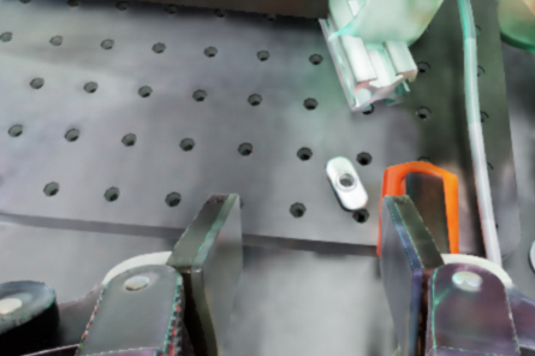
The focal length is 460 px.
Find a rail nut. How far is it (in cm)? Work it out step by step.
Pixel: (352, 203)
Opposite edges: (333, 158), (358, 210)
Span in the image = sqrt((358 - 333)**2 + (210 - 158)**2) = 58 px
Actual span ~ 2.5 cm
Depth = focal length * actual span / span in the image = 460 * 2.5 / 58 = 19.8 cm
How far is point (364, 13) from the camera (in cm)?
18.2
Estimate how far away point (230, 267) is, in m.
0.106
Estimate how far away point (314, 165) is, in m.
0.193
